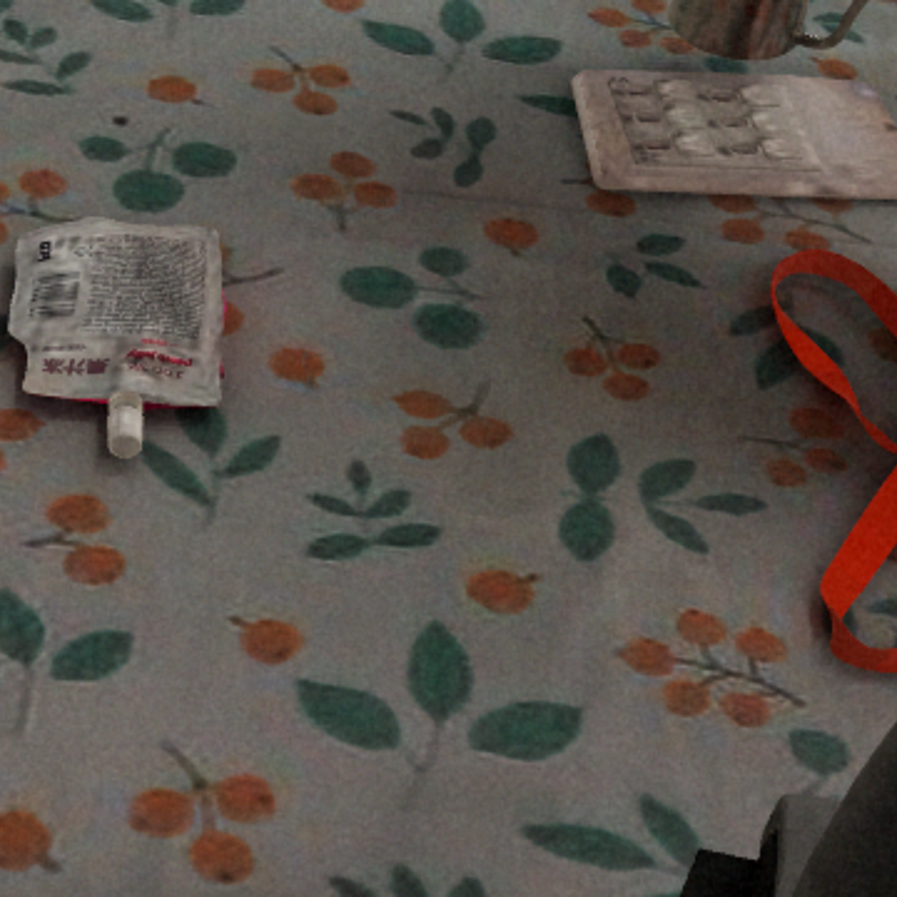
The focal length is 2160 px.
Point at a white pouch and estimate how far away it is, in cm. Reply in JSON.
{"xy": [158, 327], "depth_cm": 93.6}
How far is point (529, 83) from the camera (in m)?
1.148
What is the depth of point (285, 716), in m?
0.809
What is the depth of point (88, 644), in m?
0.827
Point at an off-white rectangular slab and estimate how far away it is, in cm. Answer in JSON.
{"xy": [791, 130], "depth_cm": 110.9}
